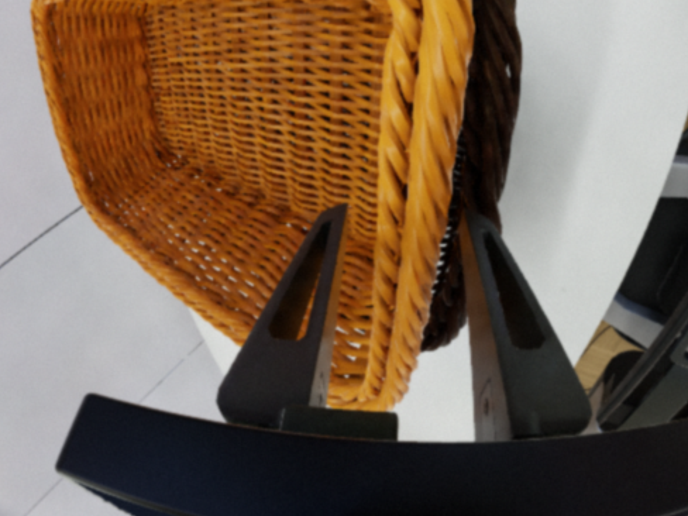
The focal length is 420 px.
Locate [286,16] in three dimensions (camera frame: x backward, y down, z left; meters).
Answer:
(-0.173, -0.113, 0.028)

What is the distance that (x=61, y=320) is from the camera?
1.745 ft

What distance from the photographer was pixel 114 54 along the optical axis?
24.1 cm

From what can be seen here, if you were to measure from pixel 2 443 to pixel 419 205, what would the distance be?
75.2 centimetres

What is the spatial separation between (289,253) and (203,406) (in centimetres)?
82.3

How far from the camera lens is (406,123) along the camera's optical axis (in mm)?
87

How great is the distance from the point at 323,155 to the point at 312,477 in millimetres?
178

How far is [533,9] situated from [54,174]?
0.56 metres

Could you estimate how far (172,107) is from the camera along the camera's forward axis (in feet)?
0.92

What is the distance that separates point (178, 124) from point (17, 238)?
0.36 m

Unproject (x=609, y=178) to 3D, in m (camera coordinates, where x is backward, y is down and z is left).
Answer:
(-0.189, -0.040, -0.142)

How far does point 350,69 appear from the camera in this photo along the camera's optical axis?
0.573ft

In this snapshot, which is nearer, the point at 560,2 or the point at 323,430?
the point at 323,430

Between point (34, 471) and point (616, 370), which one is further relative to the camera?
point (34, 471)

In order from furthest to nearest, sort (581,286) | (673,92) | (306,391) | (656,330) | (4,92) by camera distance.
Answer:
(656,330)
(4,92)
(581,286)
(673,92)
(306,391)

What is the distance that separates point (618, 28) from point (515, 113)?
102mm

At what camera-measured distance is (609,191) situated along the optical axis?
19.3 centimetres

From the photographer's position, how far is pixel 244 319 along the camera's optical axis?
215 millimetres

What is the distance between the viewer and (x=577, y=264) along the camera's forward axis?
9.18 inches

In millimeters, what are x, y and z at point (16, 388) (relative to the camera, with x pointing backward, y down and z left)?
(-482, 209, 500)

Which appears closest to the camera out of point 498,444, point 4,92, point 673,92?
point 498,444

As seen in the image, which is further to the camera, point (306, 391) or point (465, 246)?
point (465, 246)

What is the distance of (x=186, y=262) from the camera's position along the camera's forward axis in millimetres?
244
